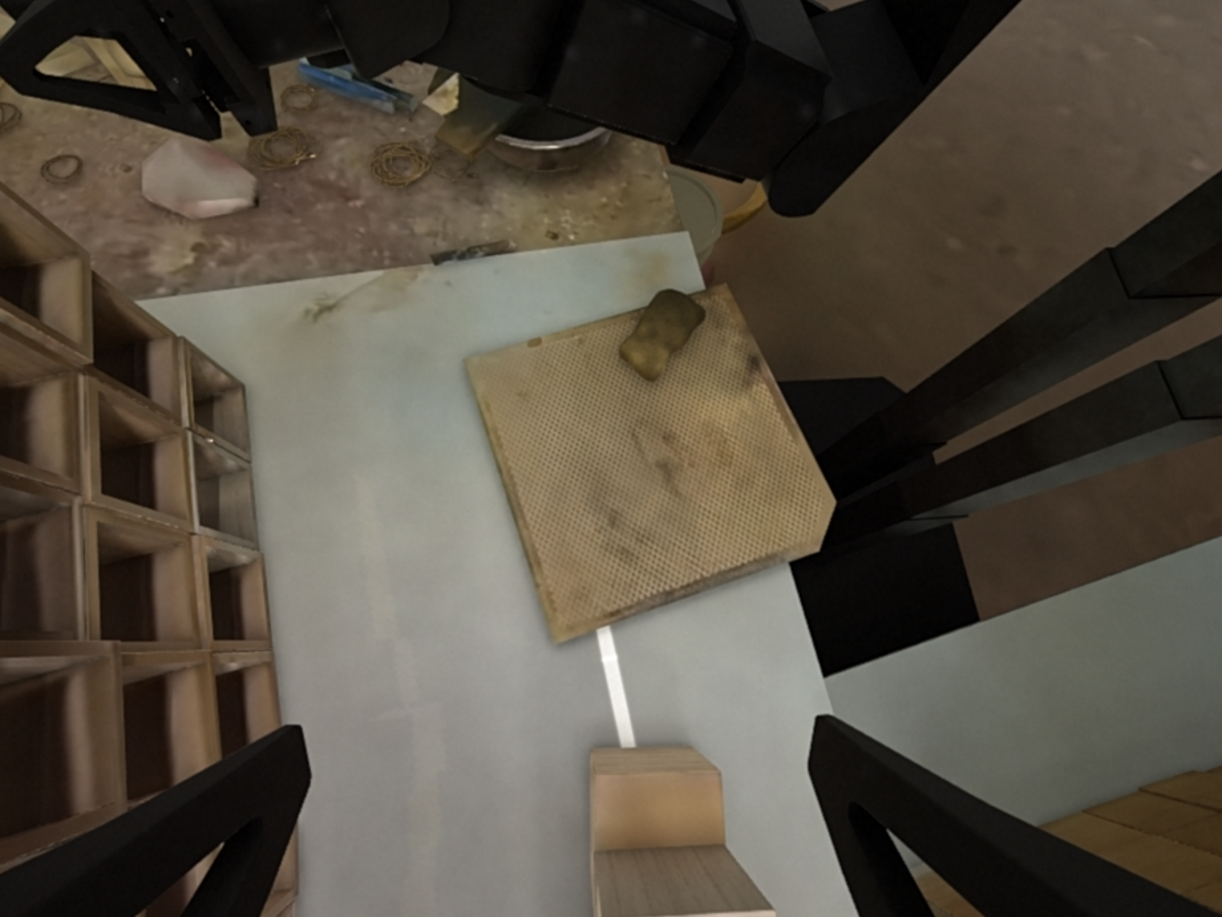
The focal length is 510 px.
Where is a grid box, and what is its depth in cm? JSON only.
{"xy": [57, 776], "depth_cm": 24.9}
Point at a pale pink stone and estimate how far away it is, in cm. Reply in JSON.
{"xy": [183, 169], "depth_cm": 57.3}
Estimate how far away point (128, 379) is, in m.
0.404
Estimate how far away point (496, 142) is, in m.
0.574
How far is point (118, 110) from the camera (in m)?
0.242
